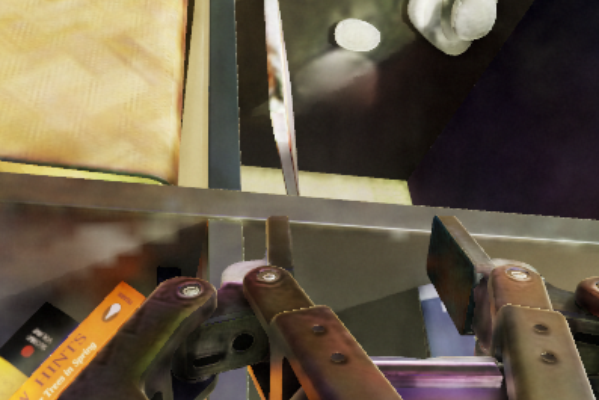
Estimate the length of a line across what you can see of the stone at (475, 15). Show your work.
Actual size ≈ 4.4 cm
Edge pixels: (451, 15), (496, 15)
Size in the image = 496 − 451 = 45 px
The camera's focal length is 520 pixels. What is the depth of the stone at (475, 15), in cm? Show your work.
Depth = focal length × actual size / size in the image = 520 × 4.4 / 45 = 50.8 cm
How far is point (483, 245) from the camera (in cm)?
26.8
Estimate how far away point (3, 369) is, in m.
0.27
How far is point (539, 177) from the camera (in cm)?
52.3
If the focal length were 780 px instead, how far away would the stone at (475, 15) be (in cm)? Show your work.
Depth = focal length × actual size / size in the image = 780 × 4.4 / 45 = 76.3 cm
